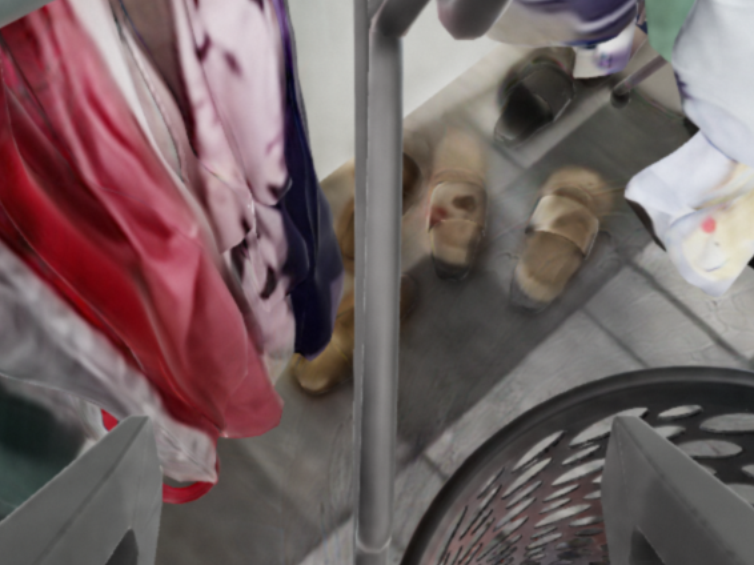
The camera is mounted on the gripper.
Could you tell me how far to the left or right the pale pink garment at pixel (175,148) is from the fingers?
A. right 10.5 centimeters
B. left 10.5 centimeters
B.
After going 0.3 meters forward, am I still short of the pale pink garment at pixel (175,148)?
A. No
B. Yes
B.
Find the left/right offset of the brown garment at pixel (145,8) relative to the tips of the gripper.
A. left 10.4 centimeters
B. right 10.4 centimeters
A.
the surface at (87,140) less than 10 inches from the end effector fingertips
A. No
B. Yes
A.
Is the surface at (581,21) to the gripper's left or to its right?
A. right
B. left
A.
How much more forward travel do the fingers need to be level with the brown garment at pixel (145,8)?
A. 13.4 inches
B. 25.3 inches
A.
